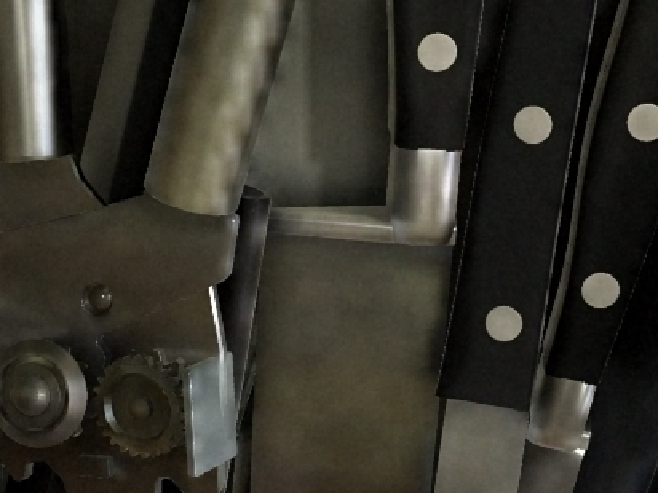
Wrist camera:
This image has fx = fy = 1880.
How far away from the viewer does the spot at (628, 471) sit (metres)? About 0.371m.
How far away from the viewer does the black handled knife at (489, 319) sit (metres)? About 0.357m.
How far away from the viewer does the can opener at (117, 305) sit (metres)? About 0.341m.
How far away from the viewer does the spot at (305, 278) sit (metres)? About 0.361m.
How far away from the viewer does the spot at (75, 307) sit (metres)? About 0.344m.
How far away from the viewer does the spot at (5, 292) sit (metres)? About 0.349m.
